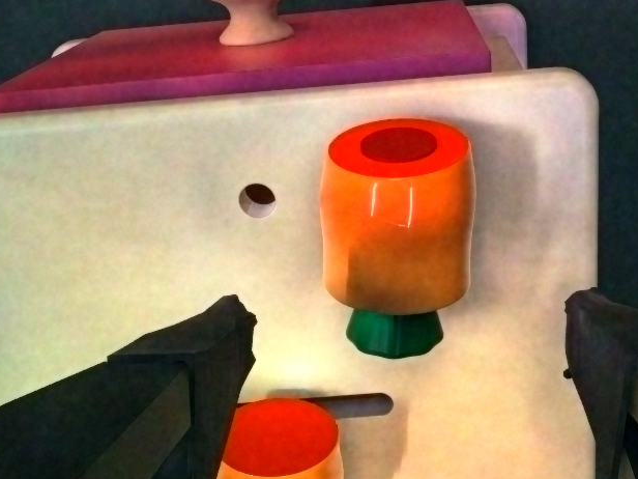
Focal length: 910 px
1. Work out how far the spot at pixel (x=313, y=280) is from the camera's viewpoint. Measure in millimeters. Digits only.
206
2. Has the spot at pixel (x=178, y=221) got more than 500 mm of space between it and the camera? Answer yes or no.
No
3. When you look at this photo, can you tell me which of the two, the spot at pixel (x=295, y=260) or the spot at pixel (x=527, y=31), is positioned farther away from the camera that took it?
spot at pixel (x=527, y=31)
